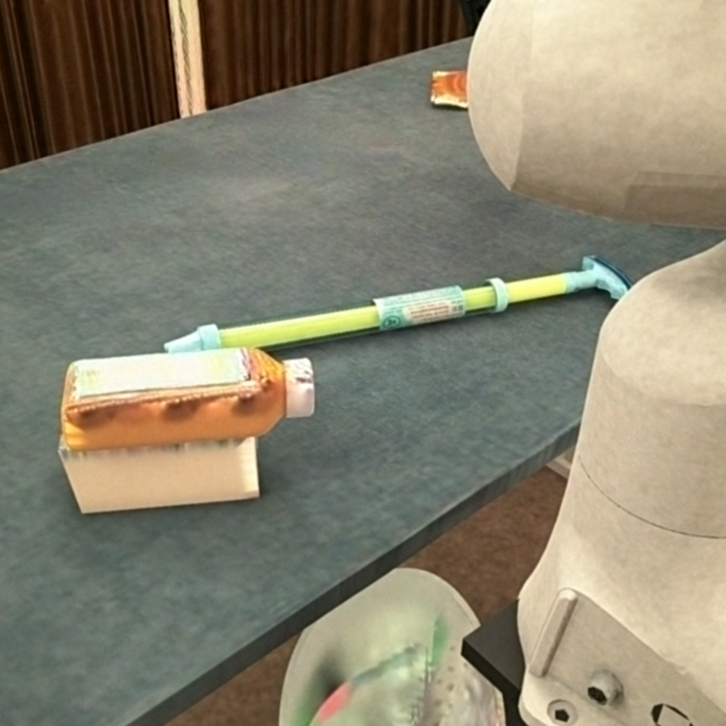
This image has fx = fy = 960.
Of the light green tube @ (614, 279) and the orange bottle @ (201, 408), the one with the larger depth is the light green tube.
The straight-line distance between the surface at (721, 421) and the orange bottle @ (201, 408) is 323 millimeters.
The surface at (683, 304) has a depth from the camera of 428 millimeters.
